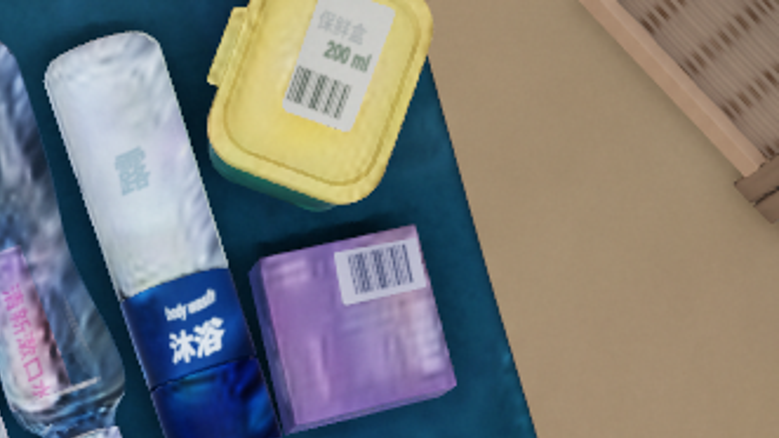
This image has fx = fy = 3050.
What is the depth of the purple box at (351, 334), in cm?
124.8
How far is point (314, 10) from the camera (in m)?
1.24
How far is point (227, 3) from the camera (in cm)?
129.6
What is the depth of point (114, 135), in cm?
124.1
